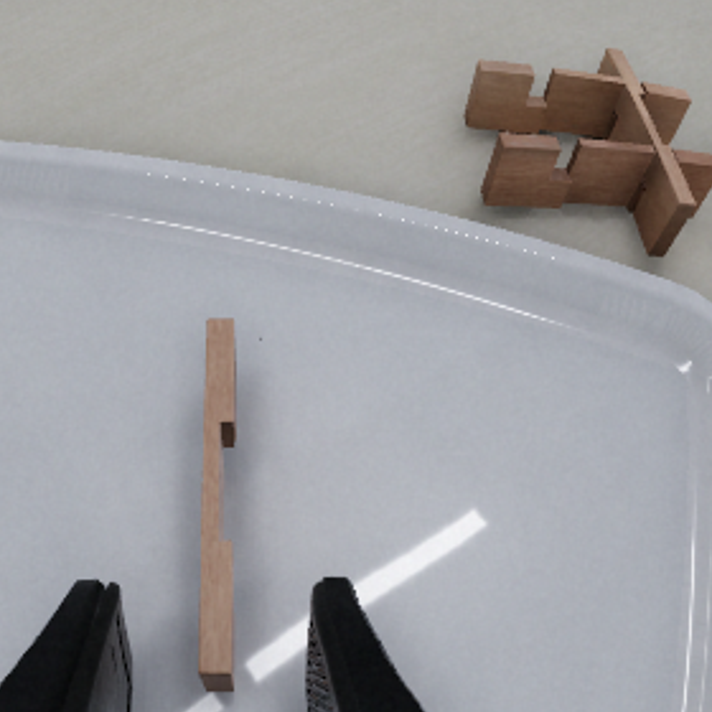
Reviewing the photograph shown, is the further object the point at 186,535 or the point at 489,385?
the point at 489,385

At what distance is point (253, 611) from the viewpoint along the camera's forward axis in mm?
154

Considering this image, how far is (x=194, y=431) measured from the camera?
0.575 ft

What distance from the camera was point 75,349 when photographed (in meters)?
0.18

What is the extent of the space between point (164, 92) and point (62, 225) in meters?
0.07

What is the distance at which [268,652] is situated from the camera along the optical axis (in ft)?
0.49

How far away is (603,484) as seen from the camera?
0.18 m

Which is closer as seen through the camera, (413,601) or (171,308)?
(413,601)

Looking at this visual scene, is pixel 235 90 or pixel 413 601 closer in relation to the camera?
pixel 413 601

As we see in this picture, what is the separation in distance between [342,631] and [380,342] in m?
0.10

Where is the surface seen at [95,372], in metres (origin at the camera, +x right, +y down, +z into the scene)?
(-0.063, 0.003, 0.181)

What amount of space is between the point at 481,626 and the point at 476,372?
0.06 meters

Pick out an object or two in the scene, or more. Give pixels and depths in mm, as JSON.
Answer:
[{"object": "notched wooden stick", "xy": [507, 97], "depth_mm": 239}]

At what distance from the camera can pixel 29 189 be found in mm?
210

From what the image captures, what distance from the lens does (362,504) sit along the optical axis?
170 millimetres

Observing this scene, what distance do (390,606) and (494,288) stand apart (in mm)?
91

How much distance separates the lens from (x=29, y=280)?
195 millimetres

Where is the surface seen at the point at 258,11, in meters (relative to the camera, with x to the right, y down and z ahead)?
(-0.033, -0.133, 0.278)
